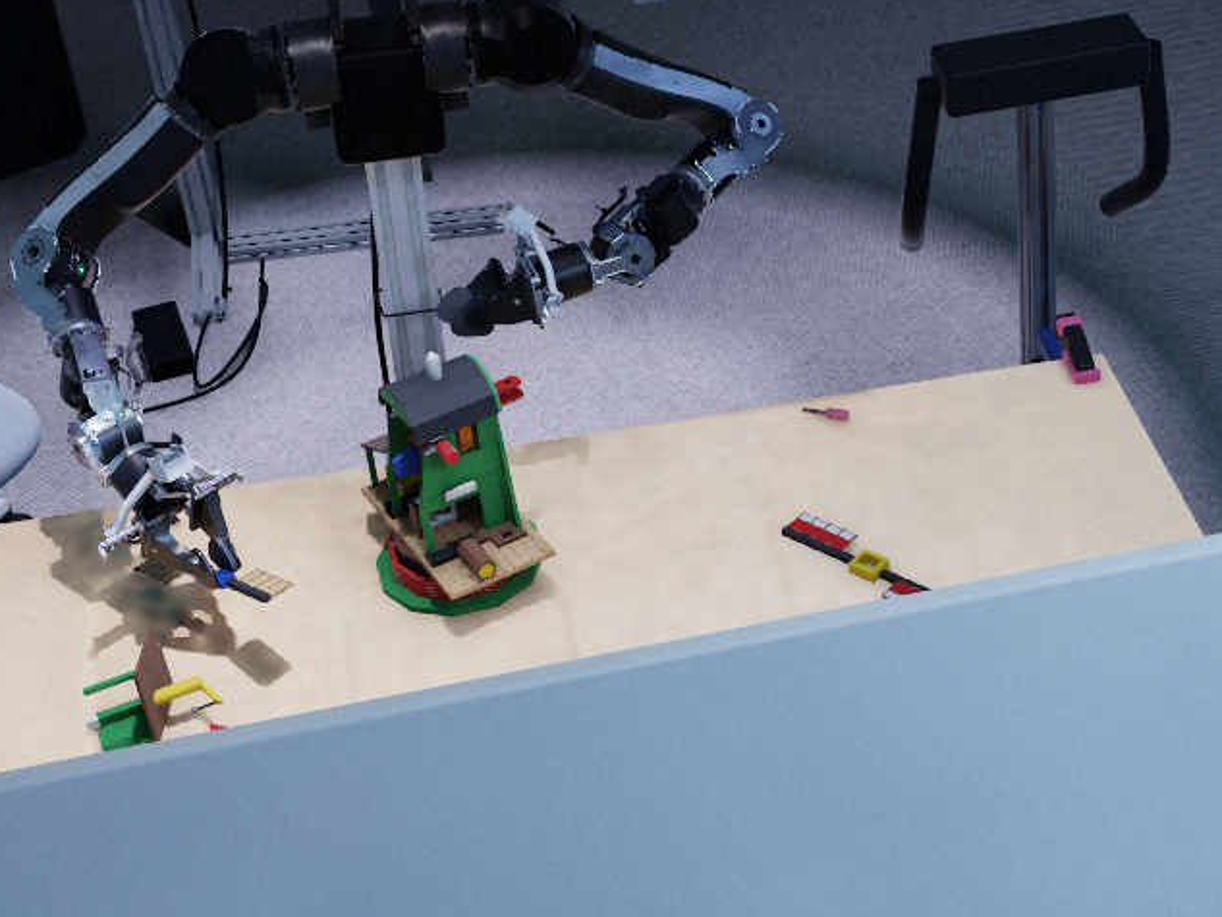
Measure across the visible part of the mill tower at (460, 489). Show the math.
Physical size ≈ 9.7 cm
Endpoints: (419, 500), (511, 477)
Size in the image = √((511 − 419)² + (500 − 477)²) = 95 px
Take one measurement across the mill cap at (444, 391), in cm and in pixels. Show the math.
Physical size ≈ 9.7 cm
Endpoints: (399, 415), (486, 371)
Size in the image = √((486 − 399)² + (415 − 371)²) = 97 px
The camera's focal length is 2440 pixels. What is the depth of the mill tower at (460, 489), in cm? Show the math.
Depth = focal length × physical size / size in the image = 2440 × 9.7 / 95 = 249.1 cm
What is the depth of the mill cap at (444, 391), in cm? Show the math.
Depth = focal length × physical size / size in the image = 2440 × 9.7 / 97 = 244.0 cm
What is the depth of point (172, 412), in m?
4.082
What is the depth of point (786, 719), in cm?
177.3
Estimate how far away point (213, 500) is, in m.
2.437
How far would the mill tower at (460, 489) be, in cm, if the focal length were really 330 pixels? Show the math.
Depth = focal length × physical size / size in the image = 330 × 9.7 / 95 = 33.7 cm
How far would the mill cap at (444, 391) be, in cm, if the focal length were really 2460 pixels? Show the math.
Depth = focal length × physical size / size in the image = 2460 × 9.7 / 97 = 246.0 cm
